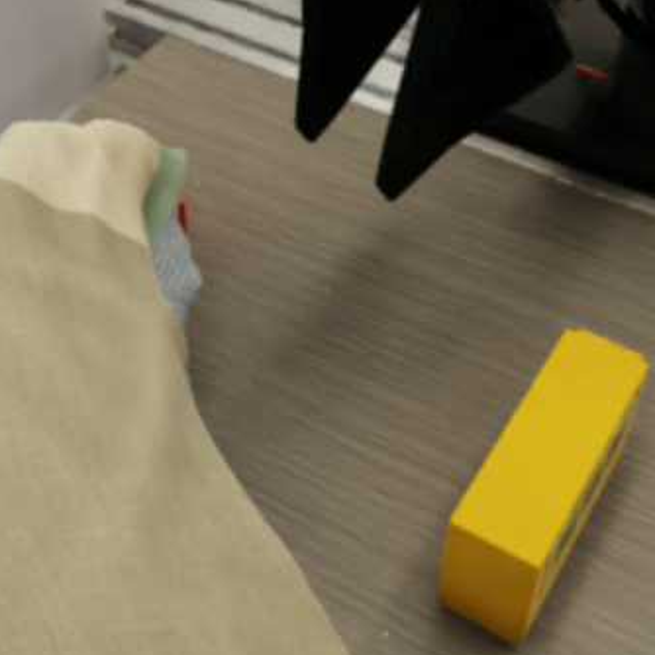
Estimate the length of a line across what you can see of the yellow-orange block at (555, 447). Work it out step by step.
True span ≈ 11.1 cm
Edge pixels: (466, 617), (611, 341)
Apparent span = sqrt((611 - 466)^2 + (617 - 341)^2) = 312 px
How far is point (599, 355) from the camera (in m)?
0.432
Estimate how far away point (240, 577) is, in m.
0.277
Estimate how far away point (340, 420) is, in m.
0.483
